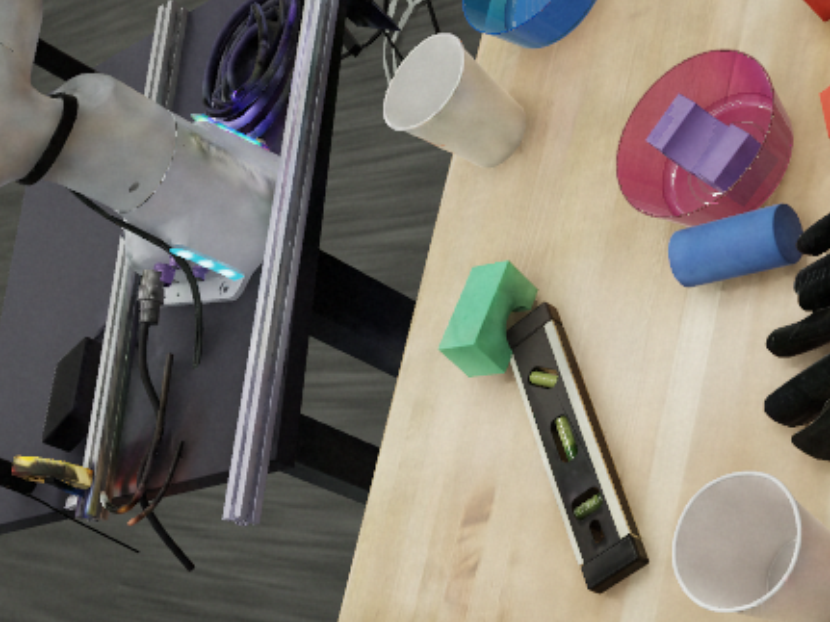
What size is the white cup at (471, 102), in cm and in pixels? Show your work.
Actual span ≈ 10.8 cm
Opposite edges: (397, 70), (525, 126)
Span in the image = √((525 − 397)² + (126 − 70)²) = 140 px
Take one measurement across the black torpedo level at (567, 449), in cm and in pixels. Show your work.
Actual span ≈ 4.5 cm
Opposite edges: (543, 458), (604, 437)
Span in the image = √((604 − 543)² + (458 − 437)²) = 65 px
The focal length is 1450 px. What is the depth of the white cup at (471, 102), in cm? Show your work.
Distance = focal length × actual span / span in the image = 1450 × 10.8 / 140 = 111.9 cm
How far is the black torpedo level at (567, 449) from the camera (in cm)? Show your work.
Distance = focal length × actual span / span in the image = 1450 × 4.5 / 65 = 100.4 cm
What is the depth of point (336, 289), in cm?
162.8
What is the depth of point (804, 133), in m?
0.94
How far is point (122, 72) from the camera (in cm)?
178.3
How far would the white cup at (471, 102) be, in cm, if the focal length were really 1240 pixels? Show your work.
Distance = focal length × actual span / span in the image = 1240 × 10.8 / 140 = 95.7 cm
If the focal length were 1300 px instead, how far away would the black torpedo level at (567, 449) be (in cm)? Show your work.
Distance = focal length × actual span / span in the image = 1300 × 4.5 / 65 = 90.0 cm
